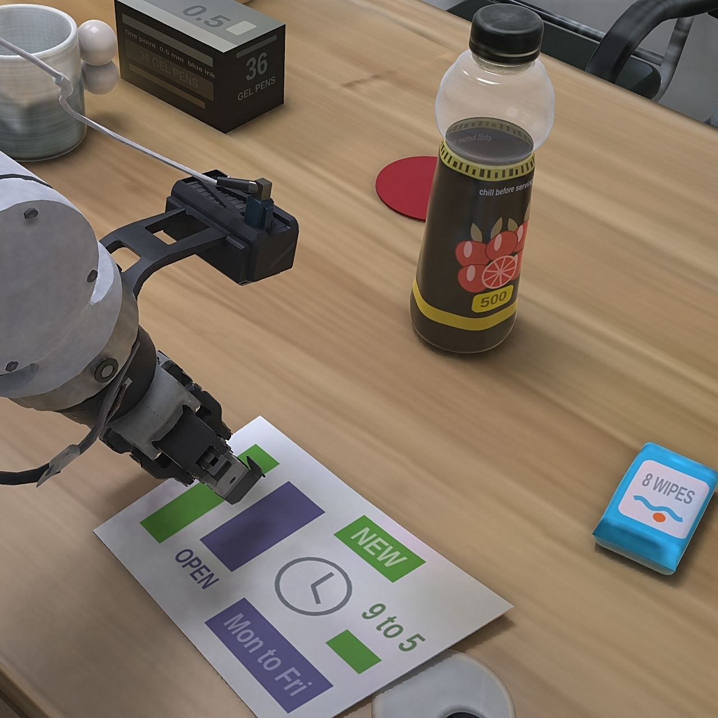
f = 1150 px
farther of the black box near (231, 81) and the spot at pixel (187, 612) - The black box near (231, 81).
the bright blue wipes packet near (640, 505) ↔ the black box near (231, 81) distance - 49.8 cm.
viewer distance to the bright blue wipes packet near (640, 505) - 66.6 cm.
